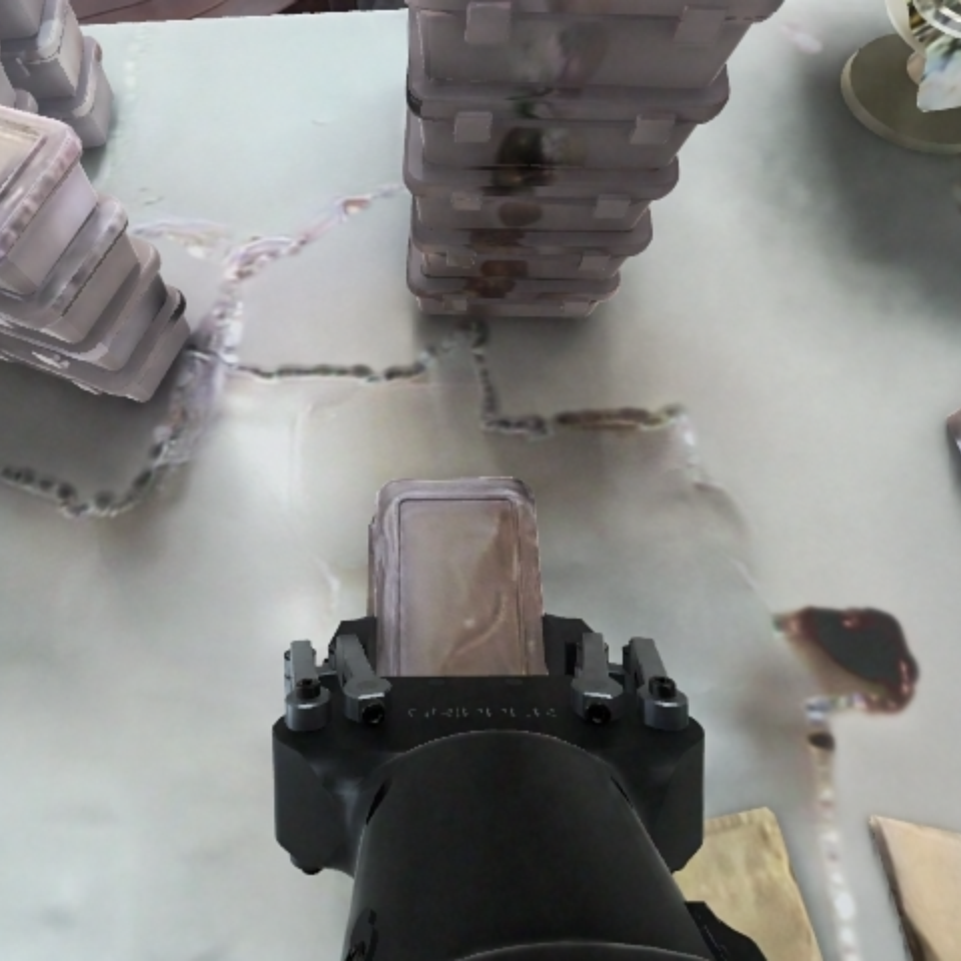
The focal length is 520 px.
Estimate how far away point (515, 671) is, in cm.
19.8
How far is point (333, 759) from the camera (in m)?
0.10
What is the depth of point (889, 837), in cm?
21.7
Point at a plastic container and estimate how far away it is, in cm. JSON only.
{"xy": [651, 119], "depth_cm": 17.9}
